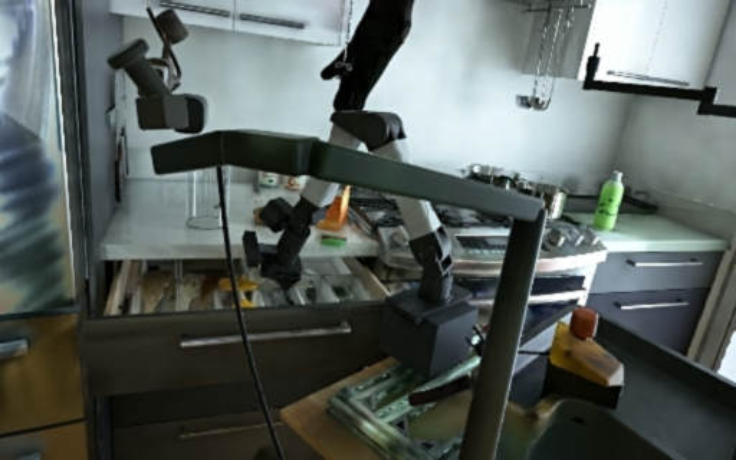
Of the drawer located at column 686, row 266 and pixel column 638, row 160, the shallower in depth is the drawer located at column 686, row 266.
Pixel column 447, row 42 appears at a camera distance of 1.9 m.
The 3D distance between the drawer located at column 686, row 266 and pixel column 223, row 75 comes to 1.8 m.
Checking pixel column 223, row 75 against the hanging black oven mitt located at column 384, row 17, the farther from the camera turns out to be pixel column 223, row 75.
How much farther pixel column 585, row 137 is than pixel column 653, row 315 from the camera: 0.4 m.
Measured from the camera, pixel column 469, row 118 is 2.1 m away.
